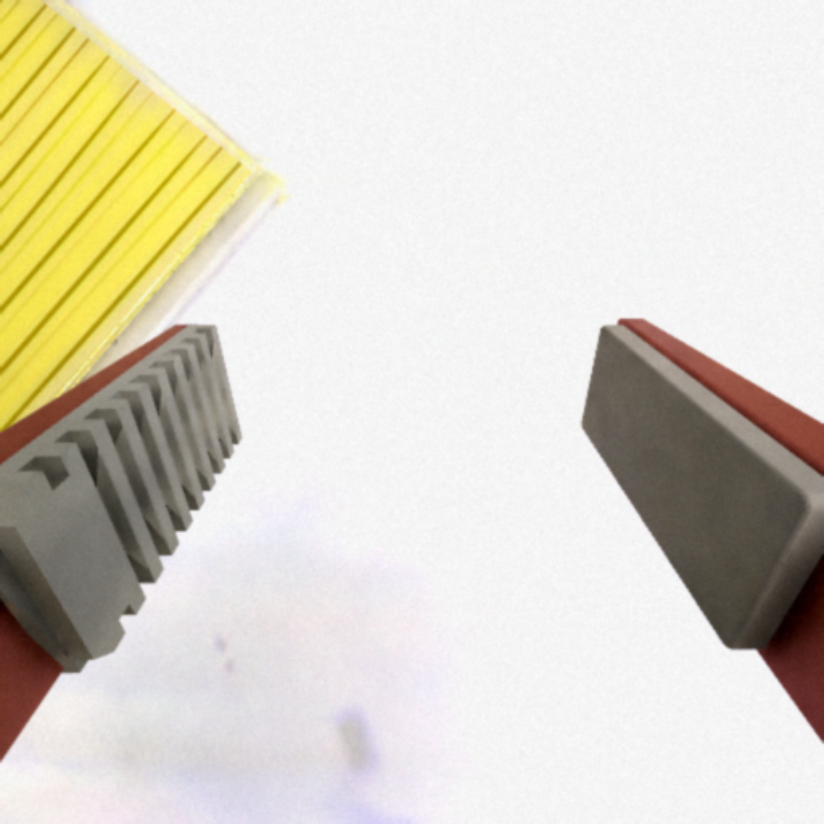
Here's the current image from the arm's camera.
(1) Tell me the end-effector-frame translation to point x=12, y=380. (Unit: mm) Use signs: + is right and down and forward.
Solution: [-224, 77, 165]
(2) Please find the distance between point x=37, y=42 and the gripper's fingertips. (Unit: mm)
Solution: 365
(3) What is the distance that the fingertips are from point x=76, y=284 (mm)?
Solution: 270
